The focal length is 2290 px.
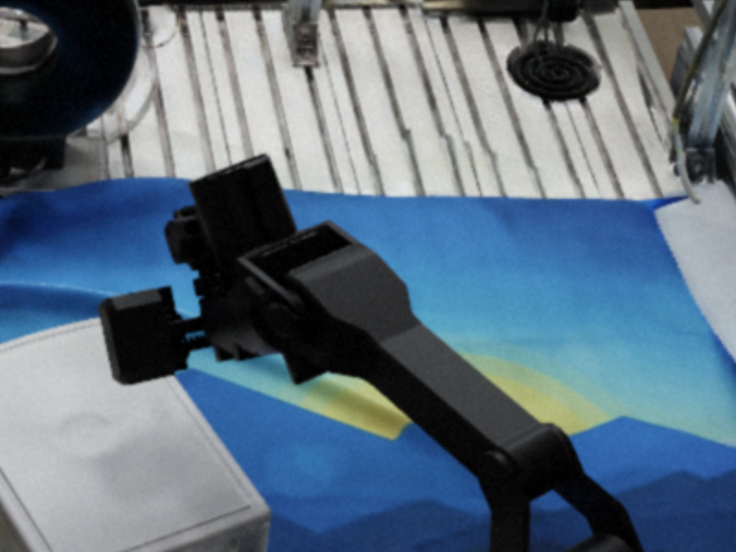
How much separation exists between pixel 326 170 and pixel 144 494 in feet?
2.255

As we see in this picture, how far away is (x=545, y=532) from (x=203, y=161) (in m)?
0.559

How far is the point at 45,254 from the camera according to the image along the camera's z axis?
2104 mm

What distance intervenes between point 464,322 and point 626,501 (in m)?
0.250

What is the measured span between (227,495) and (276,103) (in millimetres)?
785

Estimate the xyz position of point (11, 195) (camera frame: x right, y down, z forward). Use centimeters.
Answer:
(-32.9, -7.4, 211.4)

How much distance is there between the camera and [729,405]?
205.2 cm

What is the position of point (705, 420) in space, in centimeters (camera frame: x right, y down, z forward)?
(30.0, 12.8, 203.4)

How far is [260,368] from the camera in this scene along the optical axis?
2.020m

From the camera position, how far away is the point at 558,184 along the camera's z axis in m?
2.271

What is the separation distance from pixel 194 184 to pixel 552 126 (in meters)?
0.930

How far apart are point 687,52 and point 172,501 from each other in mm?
969

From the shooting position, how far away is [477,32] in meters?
2.456

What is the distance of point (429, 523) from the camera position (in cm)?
190.8

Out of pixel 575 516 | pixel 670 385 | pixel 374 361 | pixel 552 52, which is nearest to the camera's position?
pixel 374 361

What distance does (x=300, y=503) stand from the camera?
6.266 feet

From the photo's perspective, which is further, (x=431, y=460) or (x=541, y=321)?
(x=541, y=321)

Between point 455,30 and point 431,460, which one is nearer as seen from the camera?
point 431,460

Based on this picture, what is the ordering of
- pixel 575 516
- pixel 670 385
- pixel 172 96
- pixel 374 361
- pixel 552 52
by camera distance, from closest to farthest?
pixel 374 361
pixel 575 516
pixel 670 385
pixel 172 96
pixel 552 52

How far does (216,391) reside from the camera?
2.000 meters

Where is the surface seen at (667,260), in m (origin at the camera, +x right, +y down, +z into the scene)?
(0.287, -0.015, 2.198)

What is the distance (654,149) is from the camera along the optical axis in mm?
2331

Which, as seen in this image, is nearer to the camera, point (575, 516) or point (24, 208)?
point (575, 516)
